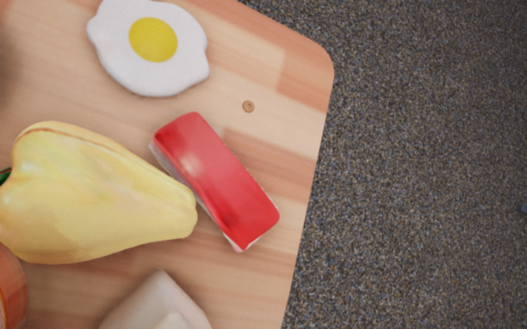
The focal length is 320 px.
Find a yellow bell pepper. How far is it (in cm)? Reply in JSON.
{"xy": [56, 163], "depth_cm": 10.3}
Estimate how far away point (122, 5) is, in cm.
15.6
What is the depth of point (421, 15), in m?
1.053
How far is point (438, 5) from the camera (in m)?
1.092
